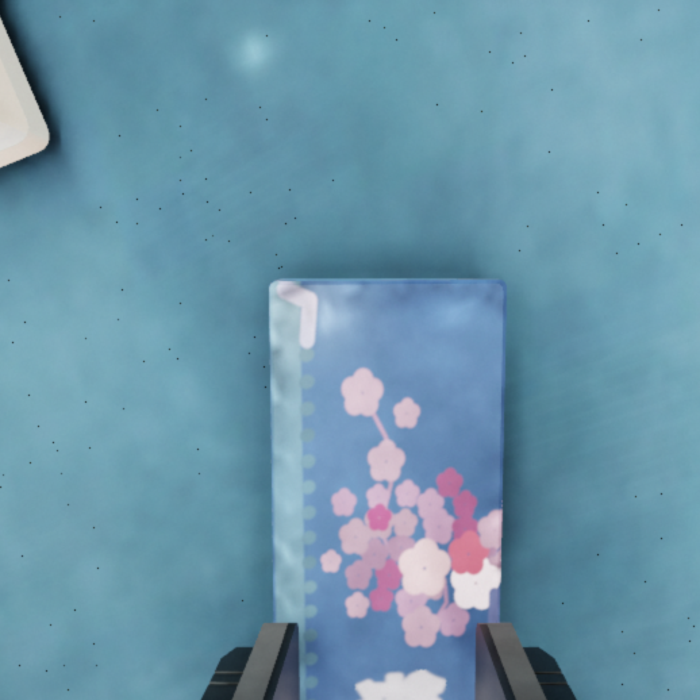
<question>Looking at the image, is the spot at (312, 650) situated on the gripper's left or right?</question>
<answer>Left.</answer>
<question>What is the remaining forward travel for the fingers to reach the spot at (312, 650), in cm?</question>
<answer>Around 1.3 cm.</answer>
